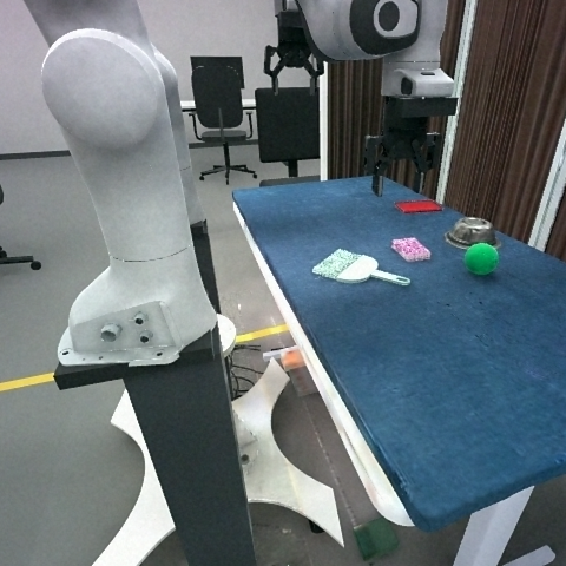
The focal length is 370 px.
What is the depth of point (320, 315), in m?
0.65
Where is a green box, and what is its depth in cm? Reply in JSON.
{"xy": [381, 541], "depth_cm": 96.8}
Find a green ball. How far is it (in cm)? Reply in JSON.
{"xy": [485, 255], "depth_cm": 73.7}
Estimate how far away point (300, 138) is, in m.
2.22
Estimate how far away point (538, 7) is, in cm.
93.3
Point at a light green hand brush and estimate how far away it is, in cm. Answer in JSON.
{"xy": [340, 257], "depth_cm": 83.0}
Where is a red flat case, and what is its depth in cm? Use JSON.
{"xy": [432, 205], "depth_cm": 113.4}
